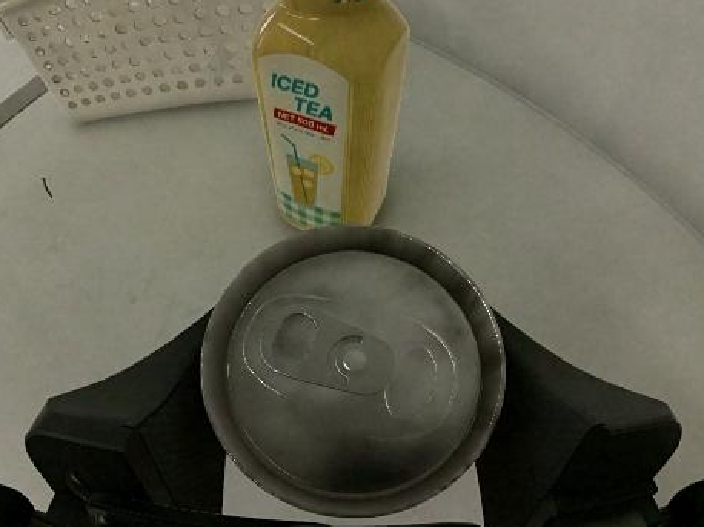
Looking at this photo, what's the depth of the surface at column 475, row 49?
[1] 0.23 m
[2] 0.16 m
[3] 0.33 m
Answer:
3
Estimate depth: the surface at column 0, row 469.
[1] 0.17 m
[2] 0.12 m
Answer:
1
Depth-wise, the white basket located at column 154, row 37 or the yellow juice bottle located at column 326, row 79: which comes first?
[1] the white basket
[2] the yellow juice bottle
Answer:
2
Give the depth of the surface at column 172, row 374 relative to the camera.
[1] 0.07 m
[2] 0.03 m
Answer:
1
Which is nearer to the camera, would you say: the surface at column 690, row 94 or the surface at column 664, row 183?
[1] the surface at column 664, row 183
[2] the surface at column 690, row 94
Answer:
2
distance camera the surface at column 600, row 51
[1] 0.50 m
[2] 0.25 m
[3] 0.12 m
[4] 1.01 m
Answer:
2
